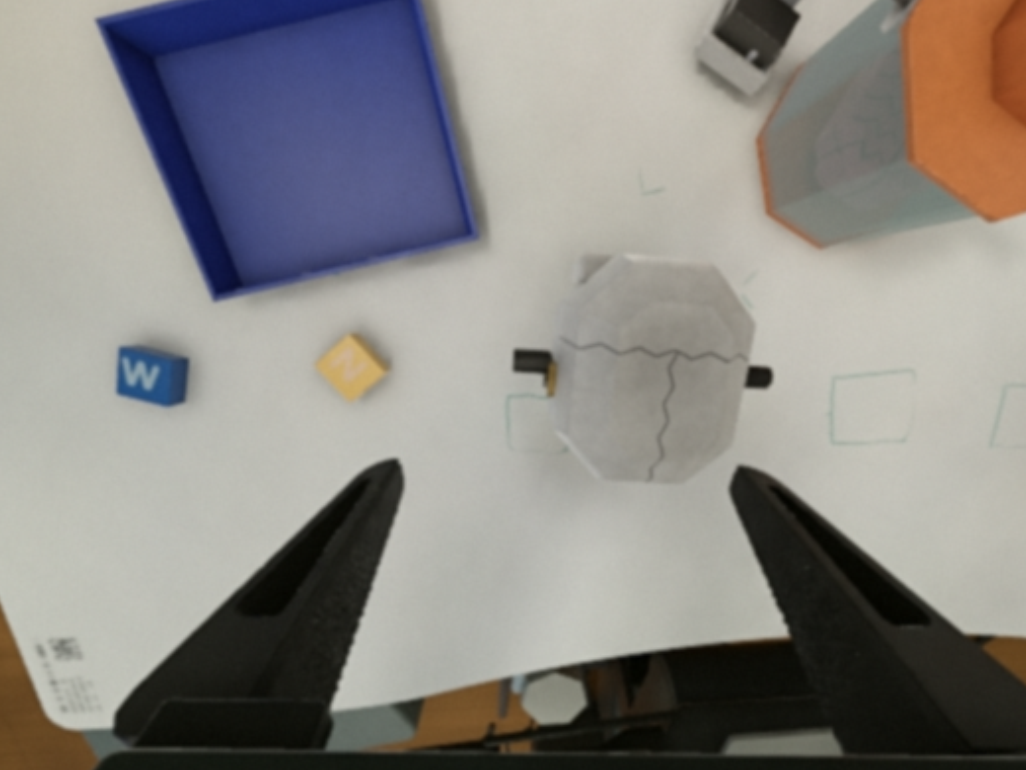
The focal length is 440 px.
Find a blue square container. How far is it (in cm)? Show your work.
Location: (251, 170)
Endpoints: (154, 161), (443, 90)
Apparent span = √((443 - 154)² + (161 - 90)²) = 298 px
True span ≈ 15.1 cm
Depth = focal length · true span / apparent span = 440 · 15.1 / 298 = 22.3 cm
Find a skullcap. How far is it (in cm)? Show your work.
Location: (659, 348)
Endpoints: (642, 481), (663, 256)
Apparent span = √((663 - 642)² + (481 - 256)²) = 226 px
True span ≈ 9.2 cm
Depth = focal length · true span / apparent span = 440 · 9.2 / 226 = 17.9 cm
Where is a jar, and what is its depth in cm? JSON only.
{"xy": [847, 162], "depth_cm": 19.5}
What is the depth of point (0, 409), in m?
0.273
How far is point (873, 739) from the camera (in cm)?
7.1
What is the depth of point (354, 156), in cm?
24.3
